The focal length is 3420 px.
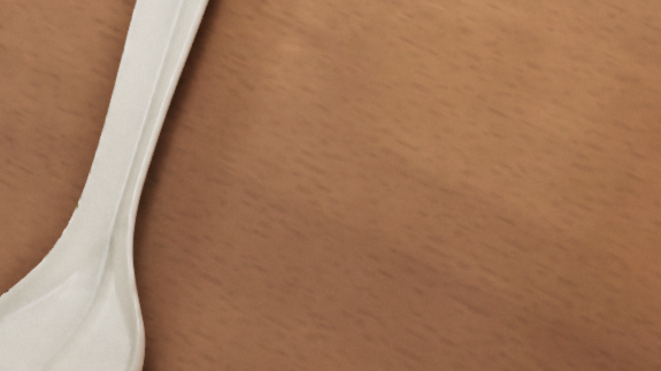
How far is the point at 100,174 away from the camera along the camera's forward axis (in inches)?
17.35

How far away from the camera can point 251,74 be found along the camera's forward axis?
45.2 cm

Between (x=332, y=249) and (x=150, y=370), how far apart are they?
2.8 centimetres

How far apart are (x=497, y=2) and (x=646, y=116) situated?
27mm

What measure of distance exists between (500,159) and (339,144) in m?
0.02

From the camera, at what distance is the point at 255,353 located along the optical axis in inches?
17.04

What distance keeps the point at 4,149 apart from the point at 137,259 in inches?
1.06

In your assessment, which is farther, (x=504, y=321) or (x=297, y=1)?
(x=297, y=1)

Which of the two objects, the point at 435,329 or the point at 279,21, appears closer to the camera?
the point at 435,329

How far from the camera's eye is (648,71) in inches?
17.19

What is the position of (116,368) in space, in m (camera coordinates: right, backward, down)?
(-0.026, -0.420, 0.022)

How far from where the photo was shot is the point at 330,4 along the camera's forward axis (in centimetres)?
45.4

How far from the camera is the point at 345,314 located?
0.43 meters

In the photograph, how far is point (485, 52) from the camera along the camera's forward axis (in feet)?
1.46

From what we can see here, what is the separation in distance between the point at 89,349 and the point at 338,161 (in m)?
0.04

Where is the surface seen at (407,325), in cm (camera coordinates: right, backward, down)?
(1.0, -42.9, 1.8)

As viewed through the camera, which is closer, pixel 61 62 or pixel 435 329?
pixel 435 329

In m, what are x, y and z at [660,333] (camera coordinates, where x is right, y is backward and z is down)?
(0.040, -0.419, 0.018)

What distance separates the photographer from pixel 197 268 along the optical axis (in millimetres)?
441

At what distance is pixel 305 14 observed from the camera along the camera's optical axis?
0.45m

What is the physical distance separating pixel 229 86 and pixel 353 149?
0.82 inches
